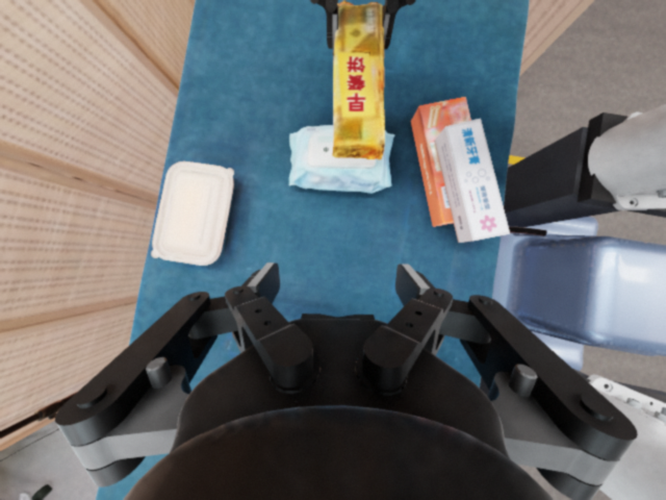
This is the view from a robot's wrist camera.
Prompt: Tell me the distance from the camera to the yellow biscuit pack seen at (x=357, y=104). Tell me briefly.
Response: 22.6 cm, roughly.

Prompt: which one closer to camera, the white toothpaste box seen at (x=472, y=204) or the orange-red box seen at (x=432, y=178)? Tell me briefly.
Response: The white toothpaste box, it seems.

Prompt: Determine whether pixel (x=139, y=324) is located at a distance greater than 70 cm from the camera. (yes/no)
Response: No

